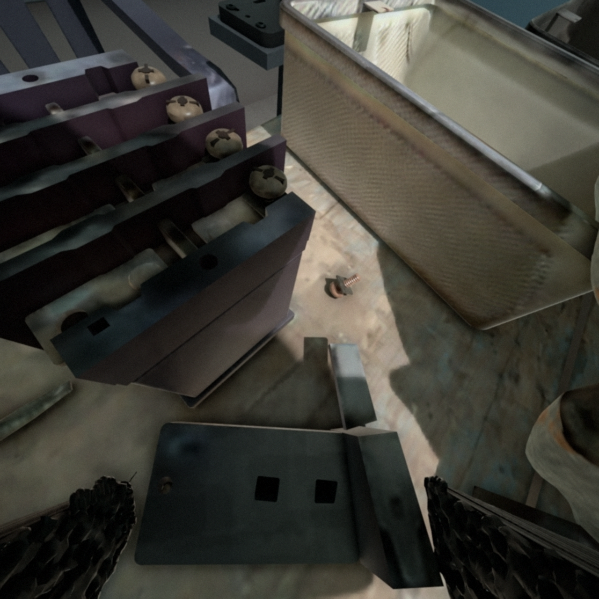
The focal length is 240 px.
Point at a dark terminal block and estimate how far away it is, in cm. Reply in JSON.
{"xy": [159, 253], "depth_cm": 5.4}
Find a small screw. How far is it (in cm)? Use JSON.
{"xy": [345, 289], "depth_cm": 11.7}
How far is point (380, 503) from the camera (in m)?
0.065
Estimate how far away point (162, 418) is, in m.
0.093
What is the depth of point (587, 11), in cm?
19.4
